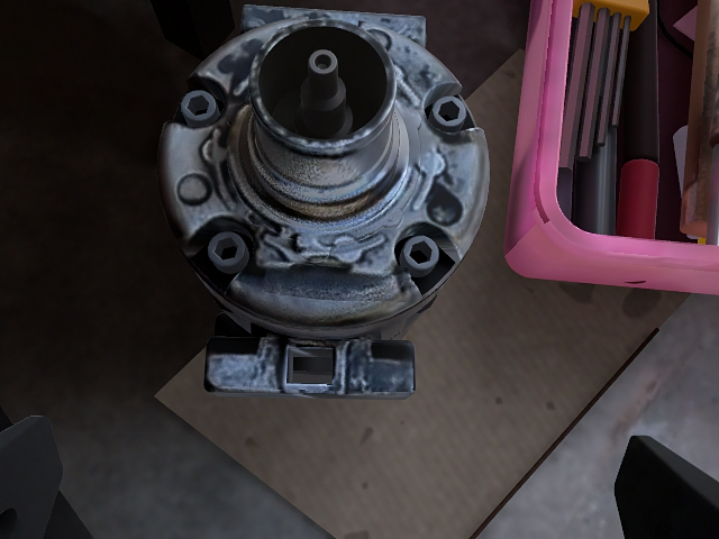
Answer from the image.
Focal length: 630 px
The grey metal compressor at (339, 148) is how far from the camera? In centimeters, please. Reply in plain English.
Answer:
The depth of the grey metal compressor at (339, 148) is 17.0 centimetres.
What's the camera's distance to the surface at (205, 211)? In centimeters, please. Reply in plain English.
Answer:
The surface at (205, 211) lies at roughly 20.9 centimetres from the camera.
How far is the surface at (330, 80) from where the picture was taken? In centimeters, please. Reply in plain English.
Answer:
The surface at (330, 80) is at a depth of 16.8 centimetres.
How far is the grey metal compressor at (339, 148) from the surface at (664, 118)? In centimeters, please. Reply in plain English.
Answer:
Going straight from the grey metal compressor at (339, 148) to the surface at (664, 118) covers 34.0 centimetres.
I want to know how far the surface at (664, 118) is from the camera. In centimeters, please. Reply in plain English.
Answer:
From where the picture was taken, the surface at (664, 118) is about 42.6 centimetres away.
